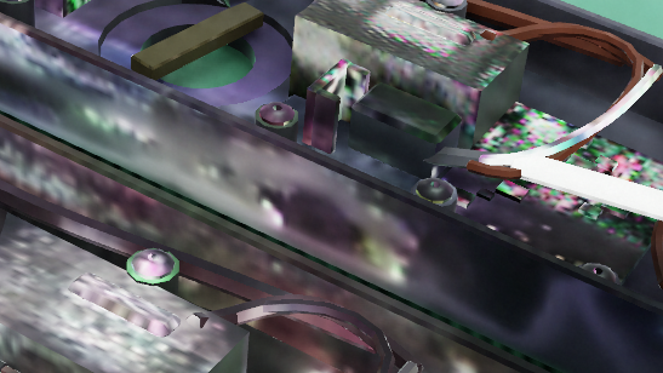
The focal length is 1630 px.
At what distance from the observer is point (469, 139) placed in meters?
0.29

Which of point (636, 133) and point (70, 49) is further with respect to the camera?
point (636, 133)

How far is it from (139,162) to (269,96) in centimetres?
3.2

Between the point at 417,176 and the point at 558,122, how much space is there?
32 millimetres

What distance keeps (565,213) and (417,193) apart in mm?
27

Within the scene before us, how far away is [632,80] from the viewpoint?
28.3 cm

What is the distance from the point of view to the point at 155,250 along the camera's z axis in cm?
23.6

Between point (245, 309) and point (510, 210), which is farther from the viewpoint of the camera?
point (510, 210)

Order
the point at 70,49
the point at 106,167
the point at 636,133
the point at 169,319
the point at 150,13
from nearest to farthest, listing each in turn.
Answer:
1. the point at 169,319
2. the point at 106,167
3. the point at 70,49
4. the point at 636,133
5. the point at 150,13

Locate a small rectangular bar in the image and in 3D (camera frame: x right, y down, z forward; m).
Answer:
[193,50], at (-0.026, -0.026, 0.309)

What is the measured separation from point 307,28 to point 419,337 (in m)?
0.08

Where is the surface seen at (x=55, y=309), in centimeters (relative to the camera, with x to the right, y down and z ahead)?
(-3.8, 1.7, 22.8)

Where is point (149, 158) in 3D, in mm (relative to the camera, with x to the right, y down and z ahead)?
(-31, -5, 283)

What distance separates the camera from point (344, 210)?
26.4 cm

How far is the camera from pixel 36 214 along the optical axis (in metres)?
0.25

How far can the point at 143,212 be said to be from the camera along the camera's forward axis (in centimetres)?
25.4

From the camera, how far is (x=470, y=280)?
0.844 ft

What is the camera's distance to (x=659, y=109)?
1.001 ft
